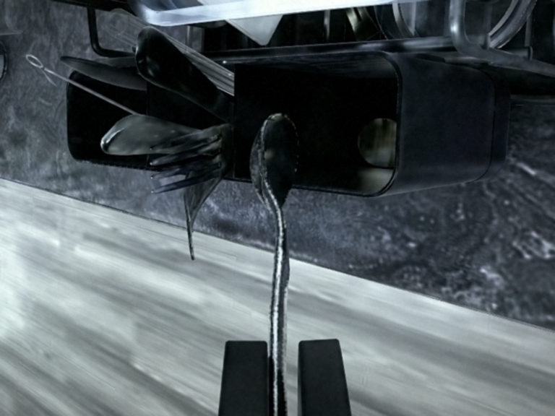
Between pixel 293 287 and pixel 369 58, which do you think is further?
pixel 293 287

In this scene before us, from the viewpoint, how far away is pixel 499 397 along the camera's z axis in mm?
1298

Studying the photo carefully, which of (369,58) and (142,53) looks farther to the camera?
(369,58)

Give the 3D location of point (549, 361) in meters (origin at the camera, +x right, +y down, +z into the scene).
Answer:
(0.525, 0.297, 1.225)

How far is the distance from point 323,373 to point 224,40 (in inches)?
15.26

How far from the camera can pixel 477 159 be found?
1.002ft

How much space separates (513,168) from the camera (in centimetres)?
38.1

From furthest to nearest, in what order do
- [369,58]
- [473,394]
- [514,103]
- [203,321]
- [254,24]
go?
[203,321], [473,394], [254,24], [514,103], [369,58]

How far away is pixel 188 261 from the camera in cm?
195.4

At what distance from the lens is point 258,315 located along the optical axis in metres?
1.76

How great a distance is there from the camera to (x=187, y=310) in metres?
1.97

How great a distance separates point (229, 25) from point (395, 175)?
0.30 metres

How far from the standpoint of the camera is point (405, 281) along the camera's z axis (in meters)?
0.44

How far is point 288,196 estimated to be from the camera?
1.659 ft

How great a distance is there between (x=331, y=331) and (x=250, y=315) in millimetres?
287

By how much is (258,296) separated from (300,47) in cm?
149.6

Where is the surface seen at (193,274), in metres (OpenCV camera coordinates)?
(-0.258, 0.203, 1.944)
